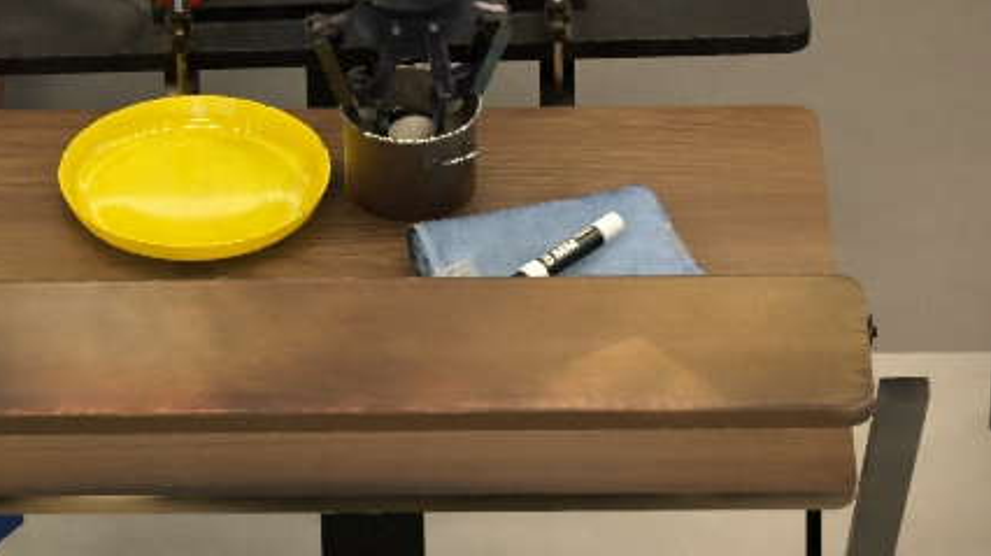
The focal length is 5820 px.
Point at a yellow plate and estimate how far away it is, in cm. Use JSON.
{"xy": [129, 182], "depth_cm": 395.4}
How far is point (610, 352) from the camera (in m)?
3.57
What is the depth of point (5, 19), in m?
4.08
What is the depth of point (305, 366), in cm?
355.9
